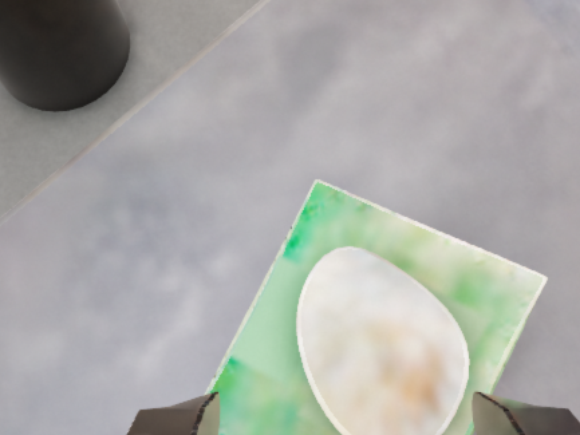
**For this image, determine the depth of the point at (573, 272). Roughly is fine.**
0.37 metres

**How far is the point at (106, 395) to the point at (279, 153)? Roughly is fine.**
0.11 metres

**Say how far the point at (573, 272) is from the point at (343, 137). Roughly is fine.**
0.10 metres

